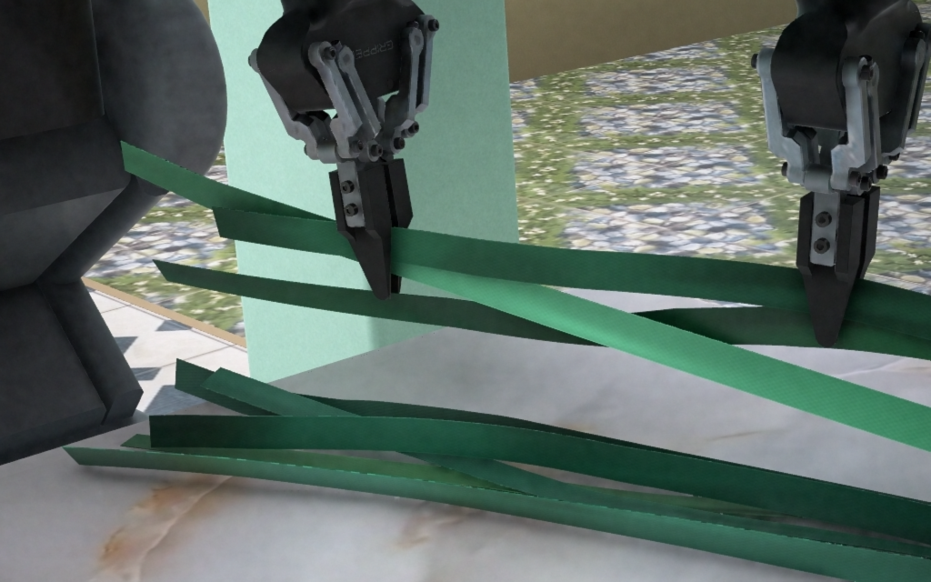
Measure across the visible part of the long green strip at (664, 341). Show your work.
Real size ≈ 1.6 cm
Endpoints: (658, 363), (670, 326)
Apparent size = √((670 - 658)² + (363 - 326)²) = 39 px
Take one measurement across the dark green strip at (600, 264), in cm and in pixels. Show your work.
Real size ≈ 1.6 cm
Endpoints: (598, 289), (602, 251)
Apparent size = √((602 - 598)² + (289 - 251)²) = 38 px
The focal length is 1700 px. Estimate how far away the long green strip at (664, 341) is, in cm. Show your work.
Depth = focal length × real size / apparent size = 1700 × 1.6 / 39 = 69.7 cm
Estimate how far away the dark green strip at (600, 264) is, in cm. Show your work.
Depth = focal length × real size / apparent size = 1700 × 1.6 / 38 = 71.6 cm
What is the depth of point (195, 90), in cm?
103.5
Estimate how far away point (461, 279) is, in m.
0.726
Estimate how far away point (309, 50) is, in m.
0.680
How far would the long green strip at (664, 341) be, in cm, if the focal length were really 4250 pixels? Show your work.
Depth = focal length × real size / apparent size = 4250 × 1.6 / 39 = 174.4 cm
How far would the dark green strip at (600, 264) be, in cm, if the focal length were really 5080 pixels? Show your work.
Depth = focal length × real size / apparent size = 5080 × 1.6 / 38 = 213.9 cm
